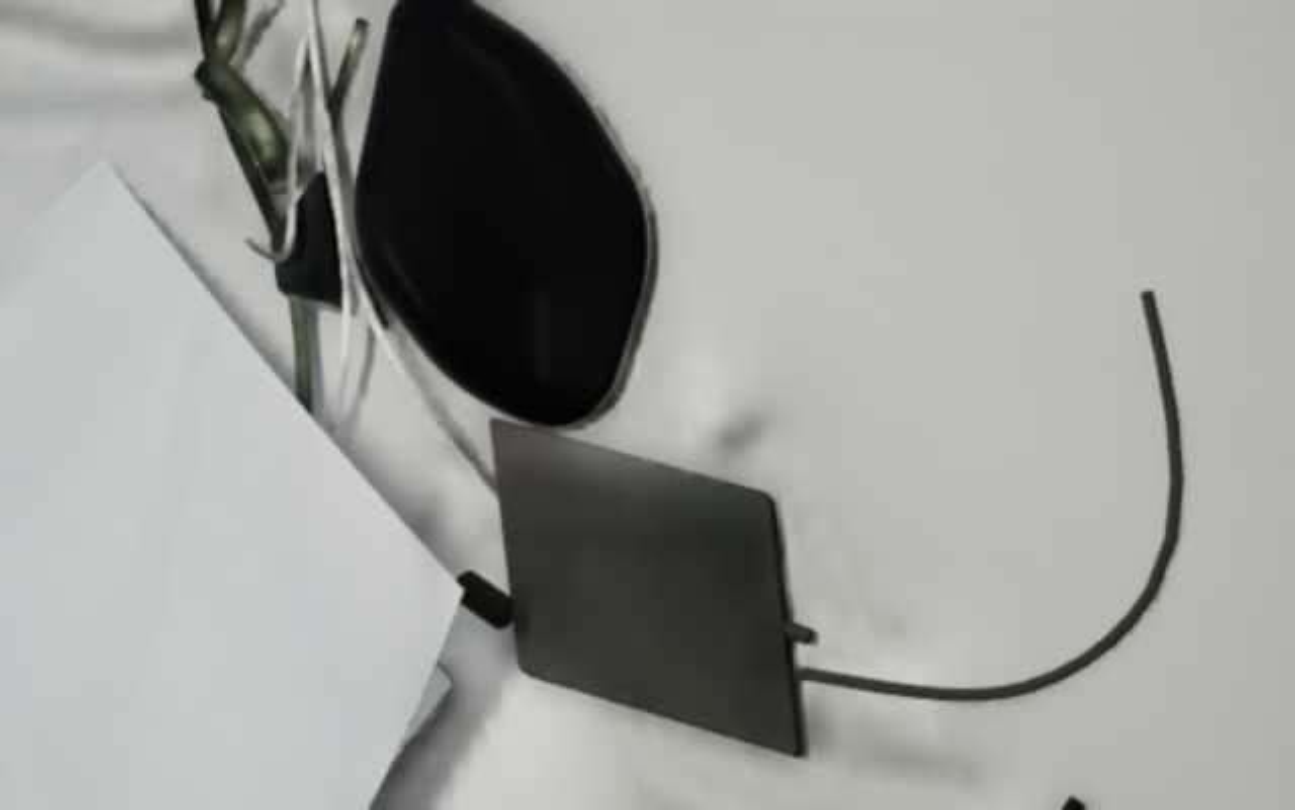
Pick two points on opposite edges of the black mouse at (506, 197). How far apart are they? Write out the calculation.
True size: about 14.5 cm
Endpoints: (467, 394), (538, 44)
Apparent size = sqrt((538 - 467)^2 + (394 - 44)^2) = 357 px
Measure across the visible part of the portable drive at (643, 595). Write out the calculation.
True size: about 9.0 cm
Endpoints: (614, 702), (679, 467)
Apparent size = sqrt((679 - 614)^2 + (702 - 467)^2) = 244 px
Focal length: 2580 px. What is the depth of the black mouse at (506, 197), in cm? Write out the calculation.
Distance from the camera = focal length * true size / apparent size = 2580 * 14.5 / 357 = 104.8 cm
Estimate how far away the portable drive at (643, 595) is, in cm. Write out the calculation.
Distance from the camera = focal length * true size / apparent size = 2580 * 9.0 / 244 = 95.2 cm
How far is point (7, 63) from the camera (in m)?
1.141
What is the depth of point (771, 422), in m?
0.954
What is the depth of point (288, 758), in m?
0.948
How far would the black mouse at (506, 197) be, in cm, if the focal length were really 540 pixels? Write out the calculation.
Distance from the camera = focal length * true size / apparent size = 540 * 14.5 / 357 = 21.9 cm
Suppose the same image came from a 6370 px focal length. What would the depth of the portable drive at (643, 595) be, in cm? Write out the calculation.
Distance from the camera = focal length * true size / apparent size = 6370 * 9.0 / 244 = 235.0 cm
